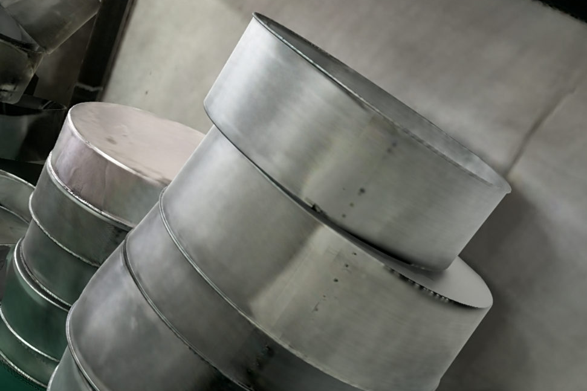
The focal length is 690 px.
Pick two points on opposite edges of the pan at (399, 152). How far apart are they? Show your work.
True size ≈ 22.6 cm
Edge pixels: (224, 66), (473, 234)
Apparent size = √((473 - 224)² + (234 - 66)²) = 300 px
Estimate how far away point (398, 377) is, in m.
0.517
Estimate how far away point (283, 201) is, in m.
0.475
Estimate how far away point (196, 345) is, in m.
0.514
